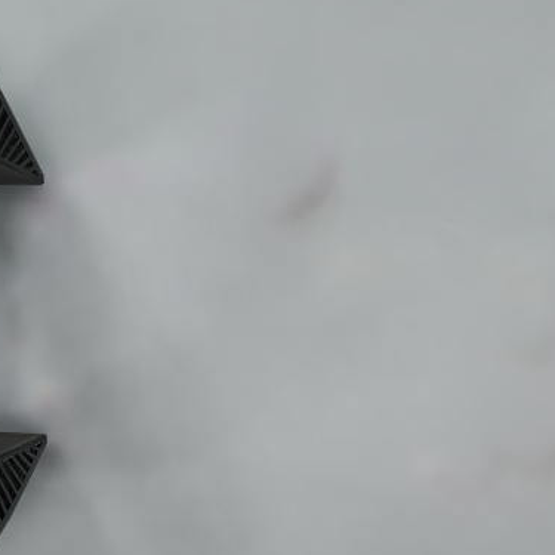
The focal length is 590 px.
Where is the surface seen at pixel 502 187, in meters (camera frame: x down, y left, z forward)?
(-0.024, -0.063, 0.174)

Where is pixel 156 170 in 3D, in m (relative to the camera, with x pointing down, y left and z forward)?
(-0.030, 0.036, 0.182)

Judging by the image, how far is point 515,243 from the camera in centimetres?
17.3

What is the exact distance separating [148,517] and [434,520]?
0.089 metres

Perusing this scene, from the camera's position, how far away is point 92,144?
0.183m

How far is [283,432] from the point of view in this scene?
174mm

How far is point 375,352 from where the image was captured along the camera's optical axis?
17.4cm

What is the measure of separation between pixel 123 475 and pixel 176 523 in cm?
2.3

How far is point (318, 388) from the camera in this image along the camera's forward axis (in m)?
0.174

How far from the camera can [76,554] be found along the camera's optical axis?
17.6 cm

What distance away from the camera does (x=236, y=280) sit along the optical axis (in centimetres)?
17.8

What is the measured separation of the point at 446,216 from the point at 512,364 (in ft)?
0.153

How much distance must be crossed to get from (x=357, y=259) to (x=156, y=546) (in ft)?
0.357

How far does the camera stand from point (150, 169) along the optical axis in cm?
18.2

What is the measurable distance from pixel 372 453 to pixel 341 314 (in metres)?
0.043

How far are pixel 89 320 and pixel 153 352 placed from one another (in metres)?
0.022

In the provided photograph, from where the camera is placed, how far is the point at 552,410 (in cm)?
16.9

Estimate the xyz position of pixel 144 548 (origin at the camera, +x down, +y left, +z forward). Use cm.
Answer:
(8.6, 4.3, 17.5)
